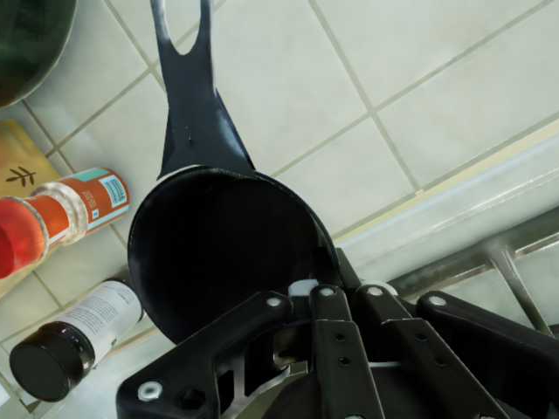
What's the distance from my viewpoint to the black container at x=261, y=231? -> I'd say 7.9 in.
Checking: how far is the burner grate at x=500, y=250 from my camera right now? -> Around 9.6 in.
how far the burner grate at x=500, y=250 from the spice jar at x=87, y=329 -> 10.7 in
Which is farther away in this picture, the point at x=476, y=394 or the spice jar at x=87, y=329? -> The spice jar at x=87, y=329 is farther.
